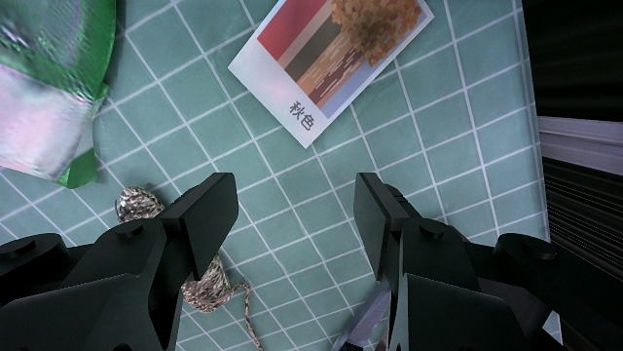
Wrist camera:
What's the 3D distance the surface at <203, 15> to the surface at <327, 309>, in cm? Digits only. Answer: 32.5
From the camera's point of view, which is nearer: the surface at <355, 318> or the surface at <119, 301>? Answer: surface at <119, 301>
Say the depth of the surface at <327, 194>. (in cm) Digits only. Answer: 21.9
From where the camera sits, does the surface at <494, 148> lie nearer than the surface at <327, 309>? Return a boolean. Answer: true
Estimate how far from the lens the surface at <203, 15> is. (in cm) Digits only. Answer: 16.7
